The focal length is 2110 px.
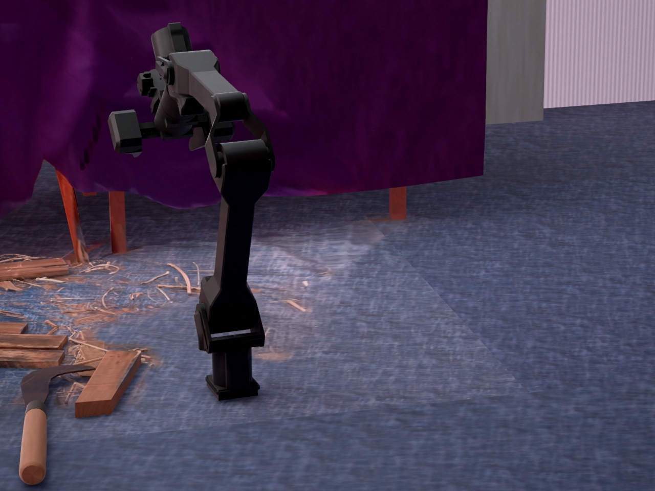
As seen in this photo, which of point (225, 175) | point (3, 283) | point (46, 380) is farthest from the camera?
point (3, 283)

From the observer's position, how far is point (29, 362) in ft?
10.251

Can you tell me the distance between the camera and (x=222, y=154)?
2.836 meters

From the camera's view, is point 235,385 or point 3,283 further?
point 3,283

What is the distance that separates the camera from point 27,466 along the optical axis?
8.928ft

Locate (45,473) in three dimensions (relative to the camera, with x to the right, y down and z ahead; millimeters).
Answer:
(-366, 296, 2732)

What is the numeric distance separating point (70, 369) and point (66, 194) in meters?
0.537

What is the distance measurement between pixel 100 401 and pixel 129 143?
42.5 cm

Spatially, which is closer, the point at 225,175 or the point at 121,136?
the point at 225,175

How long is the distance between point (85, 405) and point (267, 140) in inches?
17.98

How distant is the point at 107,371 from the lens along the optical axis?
3.057m

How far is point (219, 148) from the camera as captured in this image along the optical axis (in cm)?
284.9

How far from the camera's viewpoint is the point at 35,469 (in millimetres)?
2723

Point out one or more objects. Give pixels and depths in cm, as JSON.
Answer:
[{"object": "orange table leg", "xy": [70, 211], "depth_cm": 354.6}, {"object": "reddish-brown slat", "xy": [115, 382], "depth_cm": 301.4}]

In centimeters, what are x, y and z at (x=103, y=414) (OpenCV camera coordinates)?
(-31.5, 23.7, 295.8)

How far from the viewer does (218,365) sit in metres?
2.998

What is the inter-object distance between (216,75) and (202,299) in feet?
1.044

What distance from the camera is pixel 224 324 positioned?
299.0cm
